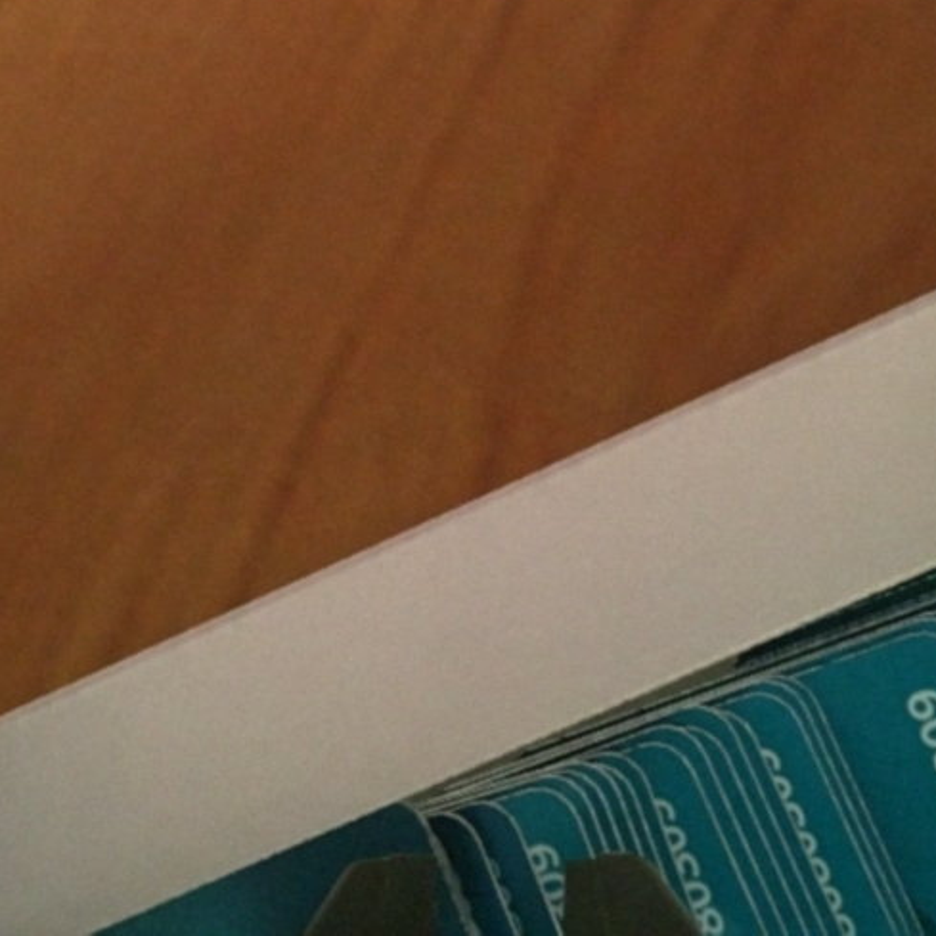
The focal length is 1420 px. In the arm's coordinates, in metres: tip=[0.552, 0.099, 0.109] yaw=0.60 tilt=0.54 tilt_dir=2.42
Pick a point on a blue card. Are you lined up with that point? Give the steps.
Blue card: pixel (485, 896)
Where the gripper would land: (528, 867)
Offset right in the image ≈ -0.003 m
Offset up in the image ≈ -0.002 m
Image right, in the arm's axes = (cos(yaw), sin(yaw)) = (cos(0.60), sin(0.60)) = (0.825, 0.565)
Image up, in the arm's axes = (-sin(yaw), cos(yaw)) = (-0.565, 0.825)
Move = offset right × image right + offset up × image up = -0.003 × (0.825, 0.565) + (-0.002) × (-0.565, 0.825) = (-0.001, -0.003) m
New position = tip + move = (0.552, 0.099) + (-0.001, -0.003) = (0.551, 0.096) m
Distance to move = √((-0.001)² + (-0.003)²) = 0.003 m
Lined up (within 0.02 m)? 0.003 < 0.02, so yes
